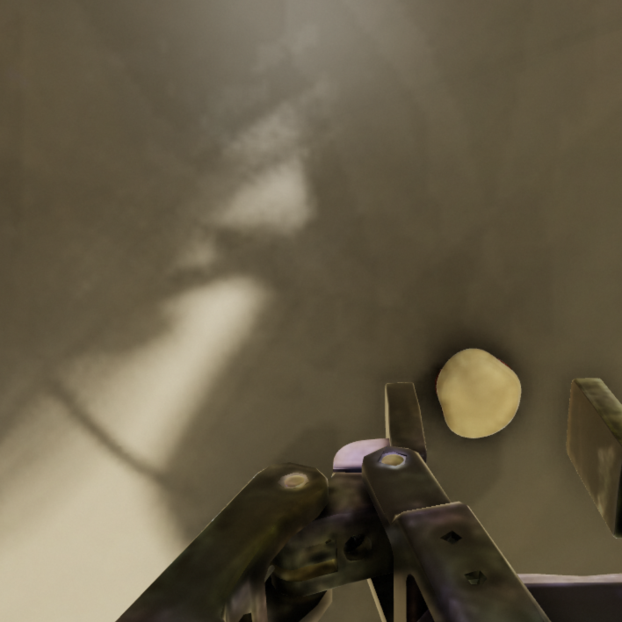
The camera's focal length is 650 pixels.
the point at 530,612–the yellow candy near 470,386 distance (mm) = 98
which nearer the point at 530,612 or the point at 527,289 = point at 530,612
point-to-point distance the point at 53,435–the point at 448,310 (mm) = 123
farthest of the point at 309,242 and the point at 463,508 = point at 309,242
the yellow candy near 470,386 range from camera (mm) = 171
